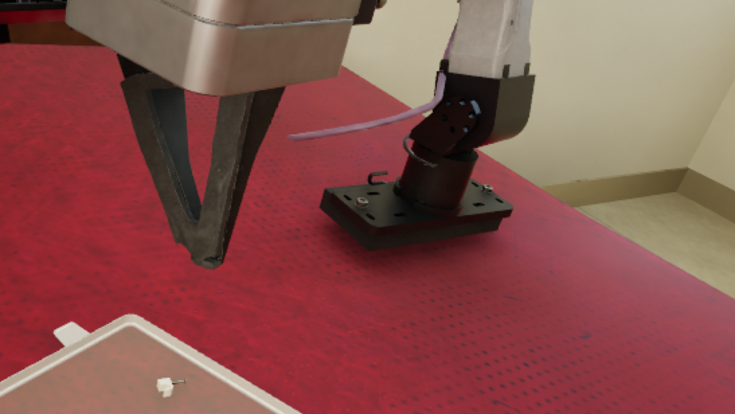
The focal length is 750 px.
Input: Which one is deeper in the image, point (556, 307) or point (346, 63)?
1) point (346, 63)
2) point (556, 307)
Output: 1
Input: whats closer to the camera point (207, 108) or point (609, 20)
1) point (207, 108)
2) point (609, 20)
Output: 1
Input: I'm checking: point (406, 0) further than 30 inches from the camera?
1) Yes
2) No
Output: 1
Input: Nearer to camera: point (66, 256), or point (141, 31)?
1) point (66, 256)
2) point (141, 31)
Output: 2
Input: In the actual world, point (346, 63) is how far from point (207, 108)?
1) 22.4 inches
2) 14.5 inches
3) 6.1 inches
4) 9.4 inches
Output: 1
